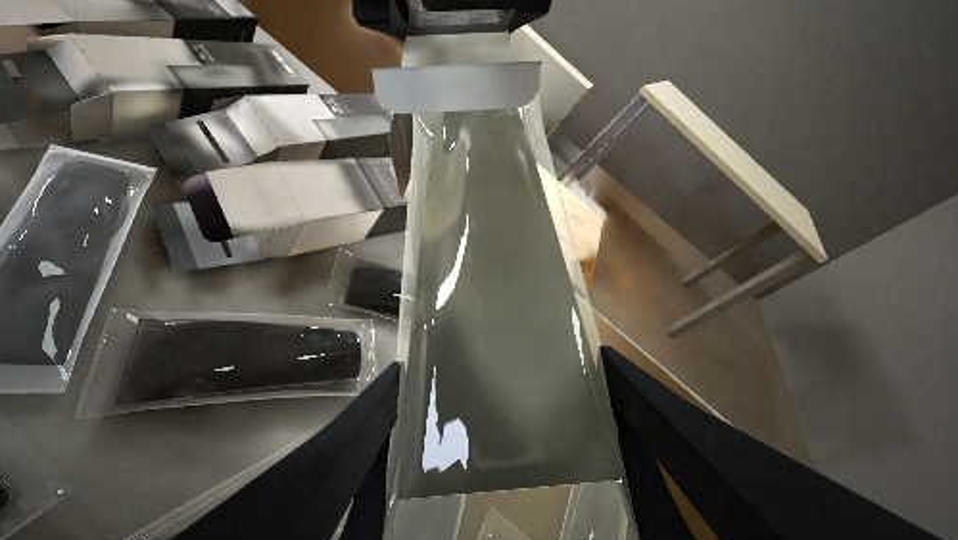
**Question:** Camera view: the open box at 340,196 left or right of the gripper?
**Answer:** Left

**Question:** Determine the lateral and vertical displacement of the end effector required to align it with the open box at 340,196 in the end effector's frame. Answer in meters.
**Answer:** Left: 0.127 meters and down: 0.041 meters

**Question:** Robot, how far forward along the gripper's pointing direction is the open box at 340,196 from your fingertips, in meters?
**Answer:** Approximately 0.254 meters

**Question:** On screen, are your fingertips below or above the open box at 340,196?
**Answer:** Below

